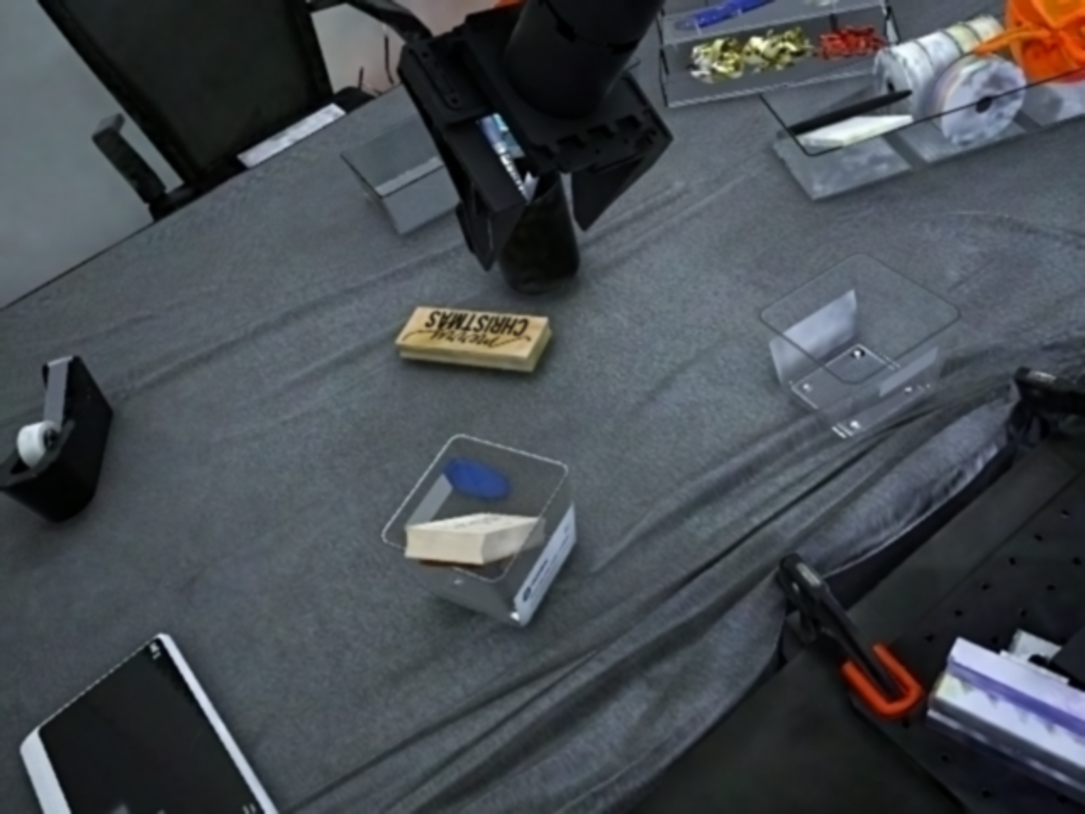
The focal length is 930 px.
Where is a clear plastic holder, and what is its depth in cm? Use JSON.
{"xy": [795, 340], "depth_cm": 70.8}
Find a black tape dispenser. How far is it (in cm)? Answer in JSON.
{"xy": [90, 411], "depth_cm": 87.2}
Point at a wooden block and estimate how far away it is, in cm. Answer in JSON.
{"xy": [499, 334], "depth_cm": 81.9}
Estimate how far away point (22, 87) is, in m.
2.054
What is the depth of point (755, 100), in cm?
102.6
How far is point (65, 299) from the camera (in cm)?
109.8
